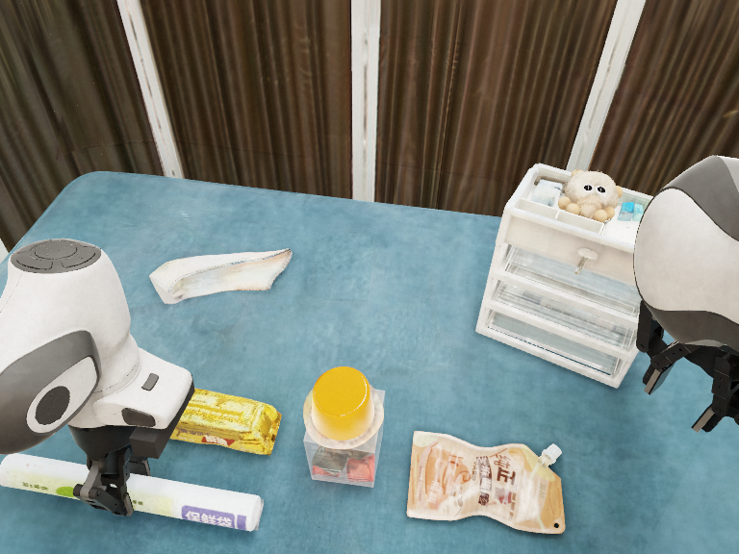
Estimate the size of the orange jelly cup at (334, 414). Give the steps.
Physical size ~ 9.3 cm
Opposite edges: (309, 434), (372, 386)
Apparent size = sqrt((372 - 309)**2 + (434 - 386)**2) = 79 px
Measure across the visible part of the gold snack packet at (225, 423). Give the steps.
Physical size ~ 6.6 cm
Opposite edges: (222, 446), (231, 395)
Apparent size = sqrt((231 - 222)**2 + (446 - 395)**2) = 52 px
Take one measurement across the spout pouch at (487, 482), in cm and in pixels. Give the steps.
Physical size ~ 18.7 cm
Opposite edges: (409, 473), (561, 491)
Apparent size = sqrt((561 - 409)**2 + (491 - 473)**2) = 153 px
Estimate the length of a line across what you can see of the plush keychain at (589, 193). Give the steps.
Physical size ~ 7.0 cm
Opposite edges: (566, 184), (618, 205)
Apparent size = sqrt((618 - 566)**2 + (205 - 184)**2) = 56 px
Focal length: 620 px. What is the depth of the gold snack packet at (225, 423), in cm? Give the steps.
Distance = focal length * physical size / apparent size = 620 * 6.6 / 52 = 78.7 cm
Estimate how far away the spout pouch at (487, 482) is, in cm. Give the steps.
Distance = focal length * physical size / apparent size = 620 * 18.7 / 153 = 75.8 cm
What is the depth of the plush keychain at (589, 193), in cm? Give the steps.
Distance = focal length * physical size / apparent size = 620 * 7.0 / 56 = 77.5 cm
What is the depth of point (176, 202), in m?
1.136
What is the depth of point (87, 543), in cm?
71.8
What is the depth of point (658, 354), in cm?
54.9
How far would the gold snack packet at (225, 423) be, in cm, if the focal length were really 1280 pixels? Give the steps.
Distance = focal length * physical size / apparent size = 1280 * 6.6 / 52 = 162.5 cm
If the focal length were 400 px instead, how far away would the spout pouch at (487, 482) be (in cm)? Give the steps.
Distance = focal length * physical size / apparent size = 400 * 18.7 / 153 = 48.9 cm
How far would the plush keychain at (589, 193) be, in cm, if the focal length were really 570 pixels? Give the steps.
Distance = focal length * physical size / apparent size = 570 * 7.0 / 56 = 71.2 cm
